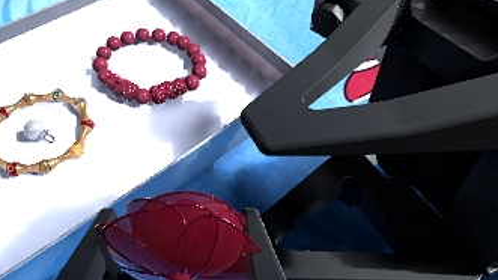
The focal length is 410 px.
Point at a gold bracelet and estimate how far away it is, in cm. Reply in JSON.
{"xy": [12, 167], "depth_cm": 25.2}
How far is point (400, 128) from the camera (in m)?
0.091
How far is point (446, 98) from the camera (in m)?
0.092
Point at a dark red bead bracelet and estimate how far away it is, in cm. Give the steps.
Pixel: (160, 89)
Edge pixels: (101, 82), (199, 47)
Apparent size = √((199 - 101)² + (82 - 47)²) = 104 px
Real size ≈ 8.0 cm
Distance from the camera = focal length · real size / apparent size = 410 · 8.0 / 104 = 31.5 cm
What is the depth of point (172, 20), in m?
0.355
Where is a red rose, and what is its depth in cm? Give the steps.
Pixel: (190, 241)
Edge pixels: (114, 218), (249, 261)
Apparent size = √((249 - 114)² + (261 - 218)²) = 142 px
Real size ≈ 3.3 cm
Distance from the camera = focal length · real size / apparent size = 410 · 3.3 / 142 = 9.5 cm
